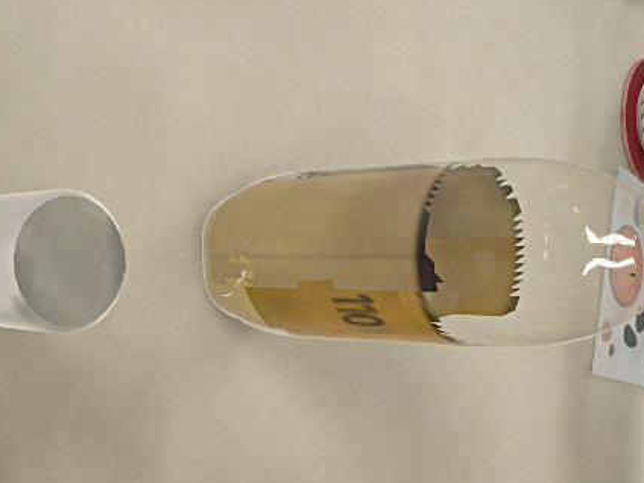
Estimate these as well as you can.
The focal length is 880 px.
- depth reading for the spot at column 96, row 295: 18.4 cm.
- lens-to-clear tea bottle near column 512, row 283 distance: 25.4 cm.
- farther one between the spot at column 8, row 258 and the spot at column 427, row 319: The spot at column 427, row 319.
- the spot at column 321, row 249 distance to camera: 29.5 cm.
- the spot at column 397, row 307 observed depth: 28.2 cm.
